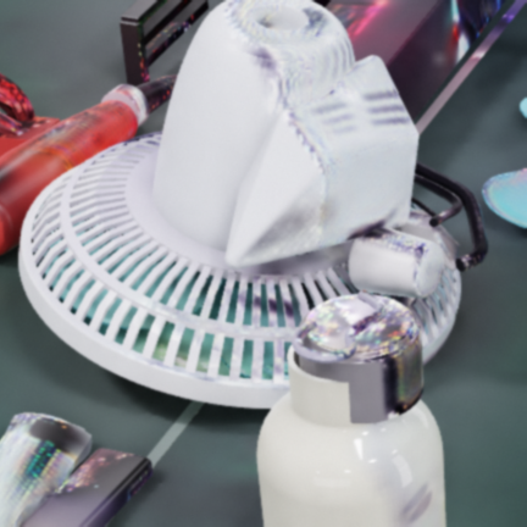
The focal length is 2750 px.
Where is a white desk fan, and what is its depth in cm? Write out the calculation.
Location: (314, 186)
Opposite edges: (135, 382), (401, 99)
Size in pixels = sqrt((401 - 135)**2 + (382 - 99)**2) = 388 px
Physical size ~ 17.7 cm
Distance = focal length * physical size / size in pixels = 2750 * 17.7 / 388 = 125.5 cm
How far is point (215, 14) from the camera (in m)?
1.265
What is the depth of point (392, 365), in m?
1.064
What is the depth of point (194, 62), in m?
1.262
